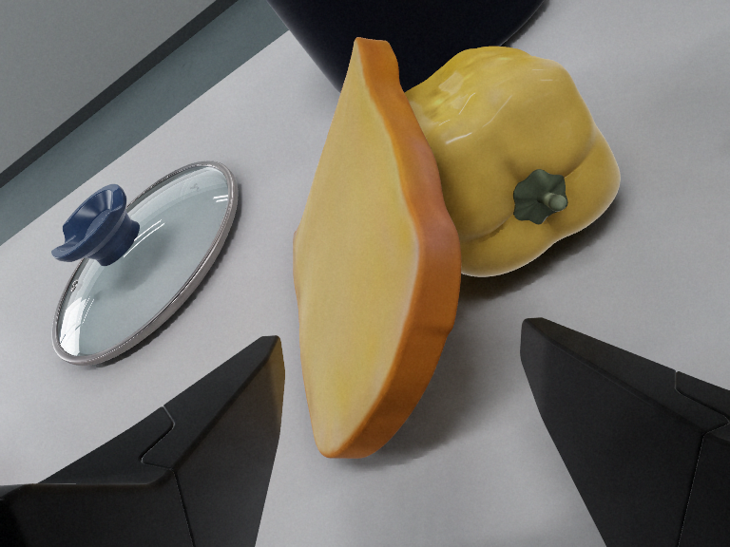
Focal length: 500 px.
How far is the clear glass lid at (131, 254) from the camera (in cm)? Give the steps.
True span ≈ 17.0 cm
Opposite edges: (51, 335), (222, 164)
Span in the image = √((222 − 51)² + (335 − 164)²) = 242 px
Depth = focal length × true span ÷ span in the image = 500 × 17.0 ÷ 242 = 35.1 cm
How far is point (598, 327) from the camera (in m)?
0.163
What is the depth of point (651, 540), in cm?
7.1
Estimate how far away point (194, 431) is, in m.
0.067
